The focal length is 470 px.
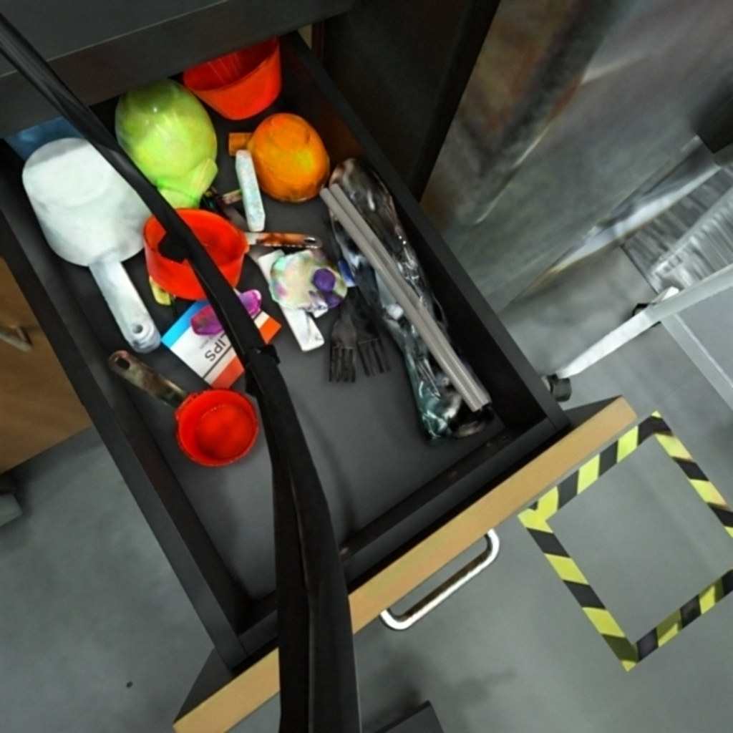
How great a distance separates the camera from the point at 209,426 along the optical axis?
370 mm

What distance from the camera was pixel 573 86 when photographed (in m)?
0.27

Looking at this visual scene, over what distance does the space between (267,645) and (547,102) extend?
364 mm

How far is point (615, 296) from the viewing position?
130.1 centimetres

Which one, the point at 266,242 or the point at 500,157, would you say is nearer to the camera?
the point at 500,157

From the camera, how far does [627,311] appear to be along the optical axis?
4.246ft

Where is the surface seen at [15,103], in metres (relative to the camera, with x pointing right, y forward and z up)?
(-0.219, 0.291, 0.164)

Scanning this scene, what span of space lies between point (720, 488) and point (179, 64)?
1.46 metres

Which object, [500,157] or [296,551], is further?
[500,157]

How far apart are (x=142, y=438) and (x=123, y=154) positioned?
0.848 feet

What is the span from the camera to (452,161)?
1.223 ft

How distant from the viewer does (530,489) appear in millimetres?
303

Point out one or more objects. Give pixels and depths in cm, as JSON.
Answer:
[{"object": "black fork", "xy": [363, 330], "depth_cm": 41.0}, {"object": "white utensil", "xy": [248, 197], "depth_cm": 37.9}, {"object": "small red measuring cup", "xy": [207, 437], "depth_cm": 36.8}, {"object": "orange fruit", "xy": [290, 150], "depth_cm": 38.2}, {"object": "iridescent flat disc", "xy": [293, 279], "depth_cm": 38.6}]

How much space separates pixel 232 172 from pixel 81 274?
15.9cm

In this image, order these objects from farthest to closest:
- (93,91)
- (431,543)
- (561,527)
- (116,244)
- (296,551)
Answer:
(561,527), (116,244), (93,91), (431,543), (296,551)

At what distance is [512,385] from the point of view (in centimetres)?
36.0

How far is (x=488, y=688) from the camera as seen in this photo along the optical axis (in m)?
1.01

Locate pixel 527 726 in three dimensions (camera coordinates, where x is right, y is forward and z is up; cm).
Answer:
(34.7, 100.2, -77.2)
